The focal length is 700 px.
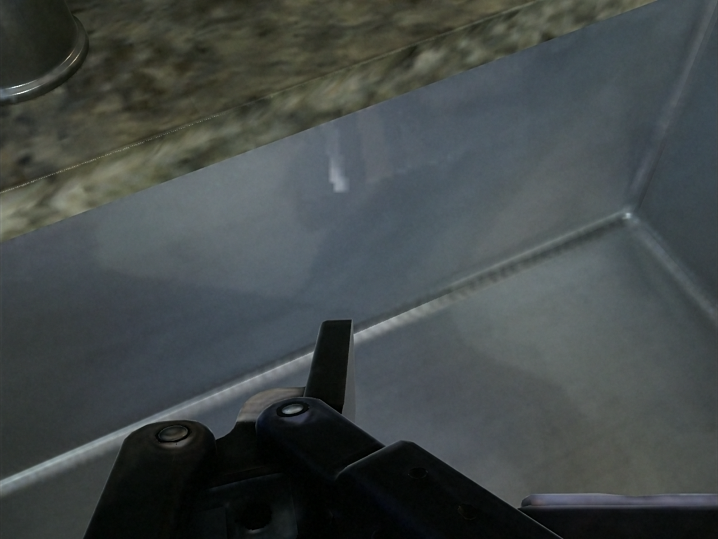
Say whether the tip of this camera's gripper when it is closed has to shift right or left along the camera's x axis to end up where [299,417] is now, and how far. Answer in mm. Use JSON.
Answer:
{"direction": "left", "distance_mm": 52}

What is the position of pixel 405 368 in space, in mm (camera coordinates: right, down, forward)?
(23, 49, 348)

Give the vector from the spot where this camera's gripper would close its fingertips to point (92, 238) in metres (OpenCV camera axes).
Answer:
(-0.133, -0.024, 0.067)

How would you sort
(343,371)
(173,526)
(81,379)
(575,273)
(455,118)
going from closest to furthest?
(173,526) → (343,371) → (455,118) → (81,379) → (575,273)

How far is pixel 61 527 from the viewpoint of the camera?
31.6cm

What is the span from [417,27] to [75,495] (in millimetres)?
256

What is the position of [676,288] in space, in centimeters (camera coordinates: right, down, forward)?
(16.5, 1.0, 36.2)

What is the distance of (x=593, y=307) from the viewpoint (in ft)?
1.179

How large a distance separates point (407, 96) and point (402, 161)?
0.032m

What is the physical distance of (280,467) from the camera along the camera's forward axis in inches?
4.30

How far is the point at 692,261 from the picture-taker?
1.174 ft

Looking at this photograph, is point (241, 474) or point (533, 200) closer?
point (241, 474)

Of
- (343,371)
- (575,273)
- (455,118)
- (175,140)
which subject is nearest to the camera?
(343,371)

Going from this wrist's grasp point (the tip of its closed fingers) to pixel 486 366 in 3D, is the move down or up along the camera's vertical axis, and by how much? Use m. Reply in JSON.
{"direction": "down", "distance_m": 0.034}

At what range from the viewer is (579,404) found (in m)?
0.331

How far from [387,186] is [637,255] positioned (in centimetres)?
16.9

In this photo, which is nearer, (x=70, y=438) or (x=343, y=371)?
(x=343, y=371)

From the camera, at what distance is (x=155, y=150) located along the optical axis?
21.3 centimetres

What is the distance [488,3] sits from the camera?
23.4 cm

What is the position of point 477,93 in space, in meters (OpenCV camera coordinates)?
(0.045, -0.066, 0.262)

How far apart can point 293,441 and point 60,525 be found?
10.30 inches

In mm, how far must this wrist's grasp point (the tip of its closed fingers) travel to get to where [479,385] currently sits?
177

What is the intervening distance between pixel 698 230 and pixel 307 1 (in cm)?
22.5

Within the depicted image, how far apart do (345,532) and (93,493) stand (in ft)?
0.874

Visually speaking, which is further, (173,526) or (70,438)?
(70,438)

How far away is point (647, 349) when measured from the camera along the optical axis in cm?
34.4

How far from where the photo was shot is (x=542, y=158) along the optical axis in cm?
31.3
